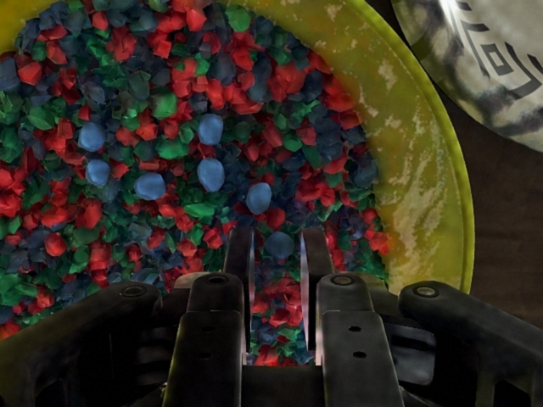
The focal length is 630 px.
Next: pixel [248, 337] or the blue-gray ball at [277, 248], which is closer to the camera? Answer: Of pixel [248, 337] and the blue-gray ball at [277, 248], the one in front from the camera's view is pixel [248, 337].
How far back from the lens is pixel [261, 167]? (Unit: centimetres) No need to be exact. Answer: The depth of pixel [261, 167] is 20 centimetres.
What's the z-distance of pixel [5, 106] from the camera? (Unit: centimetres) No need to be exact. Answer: Looking through the camera, pixel [5, 106] is about 19 centimetres away.
